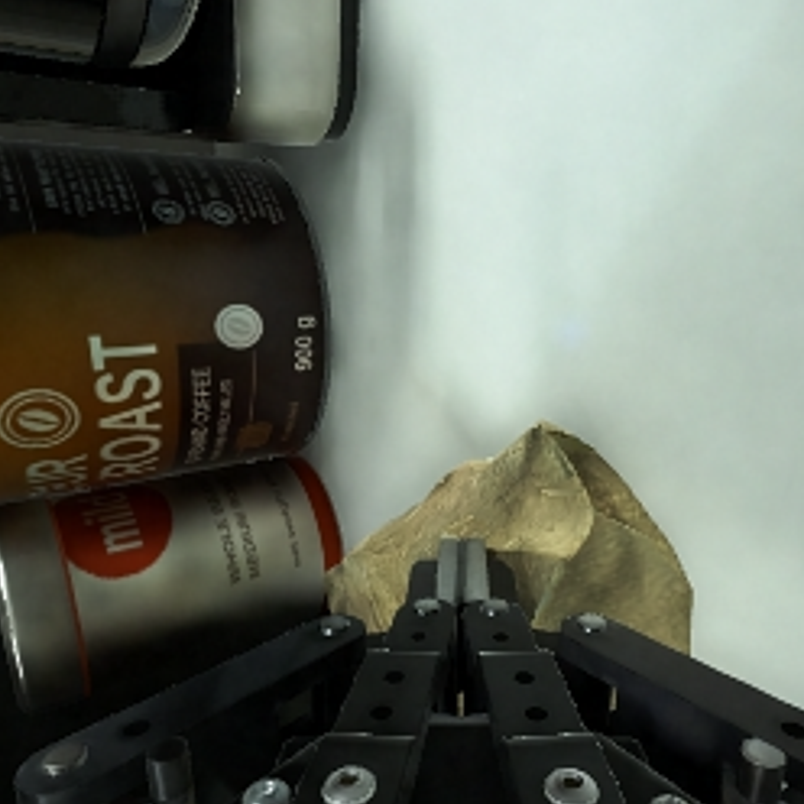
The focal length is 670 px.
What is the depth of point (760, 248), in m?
0.14
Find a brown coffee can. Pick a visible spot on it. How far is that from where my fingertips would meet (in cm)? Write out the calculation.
Where the fingertips would meet: at (461, 577), depth ~ 18.1 cm
Brown coffee can: at (108, 280), depth ~ 25.5 cm
Forward = object depth - fingertip depth = 25.5 - 18.1 = 7.4 cm
Right of the fingertips ~ -13.3 cm
Down from the fingertips ~ -9.8 cm
Straight-line distance = sqrt(forward**2 + right**2 + down**2) = sqrt(7.4**2 + (-13.3)**2 + (-9.8)**2) = 18.1 cm
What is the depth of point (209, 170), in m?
0.30
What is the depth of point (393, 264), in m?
0.26
